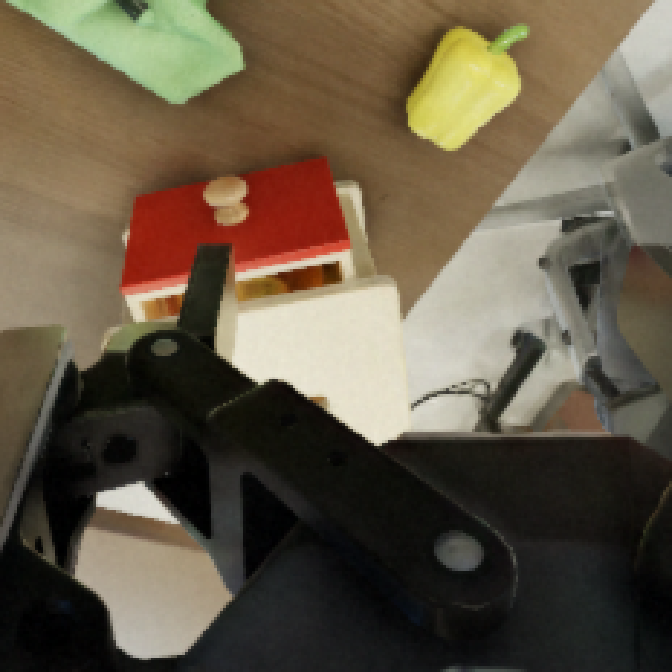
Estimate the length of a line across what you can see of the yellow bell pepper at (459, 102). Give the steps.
Physical size ≈ 6.3 cm
Edges: (435, 144), (496, 38)
Size in the image = √((496 - 435)² + (144 - 38)²) = 122 px
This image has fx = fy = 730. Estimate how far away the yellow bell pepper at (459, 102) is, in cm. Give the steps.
Distance = focal length · physical size / size in the image = 730 · 6.3 / 122 = 37.7 cm
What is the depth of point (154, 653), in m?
0.495
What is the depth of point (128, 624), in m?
0.470
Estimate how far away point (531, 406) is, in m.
1.647
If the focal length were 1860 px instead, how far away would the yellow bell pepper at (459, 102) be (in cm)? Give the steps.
Distance = focal length · physical size / size in the image = 1860 · 6.3 / 122 = 96.0 cm
